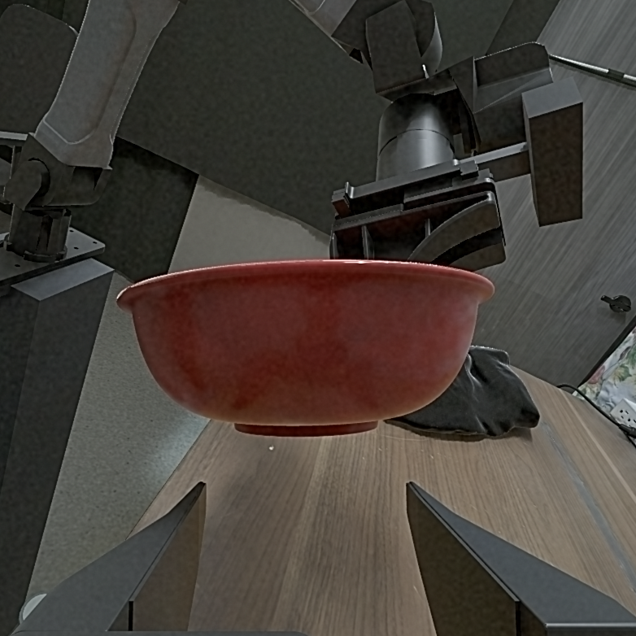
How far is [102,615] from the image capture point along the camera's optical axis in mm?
87

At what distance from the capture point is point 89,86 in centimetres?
39.7

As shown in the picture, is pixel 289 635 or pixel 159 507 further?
pixel 159 507

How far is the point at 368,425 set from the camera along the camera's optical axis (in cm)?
17.8

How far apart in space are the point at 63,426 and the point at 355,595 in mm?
548

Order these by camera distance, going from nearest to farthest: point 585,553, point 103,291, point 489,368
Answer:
1. point 585,553
2. point 103,291
3. point 489,368

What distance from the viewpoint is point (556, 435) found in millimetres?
744

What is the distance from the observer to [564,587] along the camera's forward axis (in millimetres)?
105

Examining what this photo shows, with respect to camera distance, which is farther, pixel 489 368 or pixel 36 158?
pixel 489 368

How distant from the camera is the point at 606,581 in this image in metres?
0.481

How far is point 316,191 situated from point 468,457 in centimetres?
158.0

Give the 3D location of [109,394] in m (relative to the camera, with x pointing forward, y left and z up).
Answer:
(1.563, 0.786, -0.277)

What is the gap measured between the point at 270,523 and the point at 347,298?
0.281m

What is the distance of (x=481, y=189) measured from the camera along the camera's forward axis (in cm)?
25.0

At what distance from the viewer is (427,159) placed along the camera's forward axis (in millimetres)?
288

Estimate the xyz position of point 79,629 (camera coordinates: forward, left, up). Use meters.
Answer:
(0.083, 0.046, -0.059)

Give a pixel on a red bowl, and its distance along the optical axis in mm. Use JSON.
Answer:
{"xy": [403, 341], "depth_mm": 139}

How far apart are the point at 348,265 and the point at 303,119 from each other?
1.910 m
